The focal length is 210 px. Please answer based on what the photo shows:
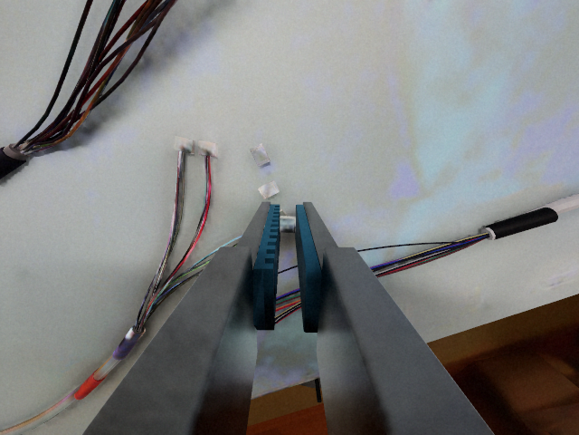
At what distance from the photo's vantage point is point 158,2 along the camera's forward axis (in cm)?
7.1

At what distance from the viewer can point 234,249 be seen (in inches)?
1.46

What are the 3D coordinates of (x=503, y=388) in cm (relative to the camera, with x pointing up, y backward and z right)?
(-85.8, -104.9, 107.6)

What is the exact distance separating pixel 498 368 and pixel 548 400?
7.06 inches

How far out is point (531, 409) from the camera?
958 millimetres

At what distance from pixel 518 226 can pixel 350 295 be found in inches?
5.28

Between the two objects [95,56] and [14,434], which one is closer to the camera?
[95,56]

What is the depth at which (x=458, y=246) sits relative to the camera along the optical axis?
0.366ft

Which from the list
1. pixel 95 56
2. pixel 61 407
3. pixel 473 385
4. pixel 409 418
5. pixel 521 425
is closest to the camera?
pixel 409 418

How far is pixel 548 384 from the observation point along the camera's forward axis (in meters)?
1.015

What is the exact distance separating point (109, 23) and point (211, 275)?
0.337 ft

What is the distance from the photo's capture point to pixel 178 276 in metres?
0.119

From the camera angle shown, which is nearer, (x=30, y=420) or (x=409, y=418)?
(x=409, y=418)

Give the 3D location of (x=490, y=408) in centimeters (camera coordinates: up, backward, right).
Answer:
(-94.7, -103.6, 100.1)

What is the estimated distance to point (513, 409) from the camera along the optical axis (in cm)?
97.5

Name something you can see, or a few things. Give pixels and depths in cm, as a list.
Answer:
- single cable (46, 414): 15.1 cm
- cable harness (8, 159): 9.5 cm
- connector housing (261, 159): 9.9 cm

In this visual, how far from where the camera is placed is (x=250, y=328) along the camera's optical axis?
0.037m

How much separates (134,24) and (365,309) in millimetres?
113
